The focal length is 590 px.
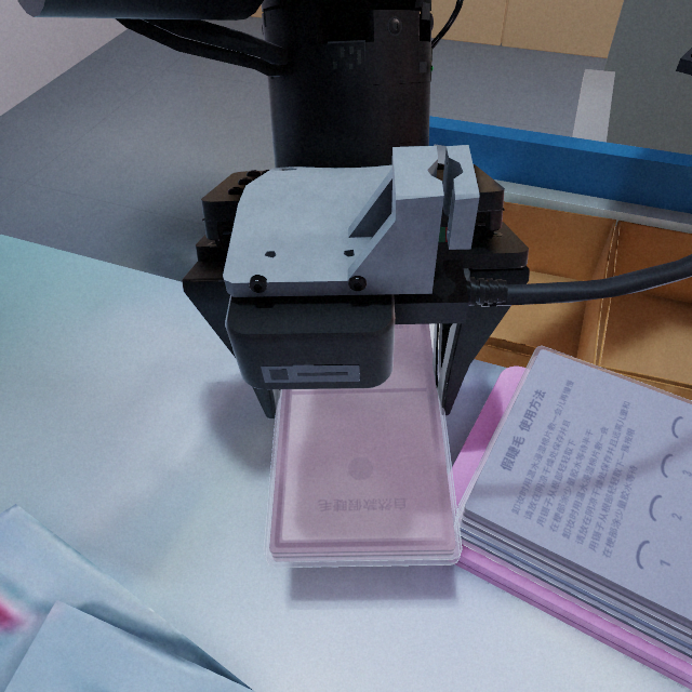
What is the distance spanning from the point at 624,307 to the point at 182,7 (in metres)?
0.52

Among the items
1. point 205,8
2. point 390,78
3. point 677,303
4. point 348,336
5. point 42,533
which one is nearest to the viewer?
point 348,336

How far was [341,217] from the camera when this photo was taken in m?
0.16

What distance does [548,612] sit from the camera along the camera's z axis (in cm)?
24.3

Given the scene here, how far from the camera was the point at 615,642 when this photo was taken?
23.0cm

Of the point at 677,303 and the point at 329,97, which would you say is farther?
the point at 677,303

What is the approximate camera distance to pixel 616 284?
0.15 meters

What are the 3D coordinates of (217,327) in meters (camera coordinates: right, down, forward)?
(-0.048, -0.007, 0.219)

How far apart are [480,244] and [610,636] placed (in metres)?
0.16

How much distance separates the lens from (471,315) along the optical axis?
214 mm

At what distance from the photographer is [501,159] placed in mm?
552

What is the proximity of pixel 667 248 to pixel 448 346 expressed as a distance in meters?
0.40

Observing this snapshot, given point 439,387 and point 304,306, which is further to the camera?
point 439,387

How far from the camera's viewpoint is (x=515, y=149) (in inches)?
21.27

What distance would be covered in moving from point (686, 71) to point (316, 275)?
0.59 meters

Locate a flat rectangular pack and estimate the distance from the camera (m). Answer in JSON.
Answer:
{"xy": [553, 581], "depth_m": 0.230}

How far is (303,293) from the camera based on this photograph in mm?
144

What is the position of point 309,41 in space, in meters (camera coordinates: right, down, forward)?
(-0.011, -0.093, 0.178)
